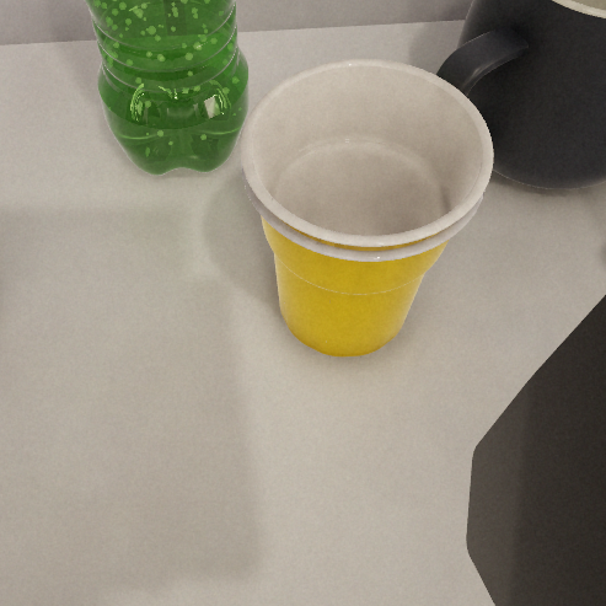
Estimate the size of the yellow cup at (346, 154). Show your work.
Actual span ≈ 7.3 cm
Endpoints: (241, 154), (492, 154)
Span in pixels = 492 − 241 = 251 px
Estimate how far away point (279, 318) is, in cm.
30.8
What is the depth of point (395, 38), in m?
0.39
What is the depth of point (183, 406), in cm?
29.0
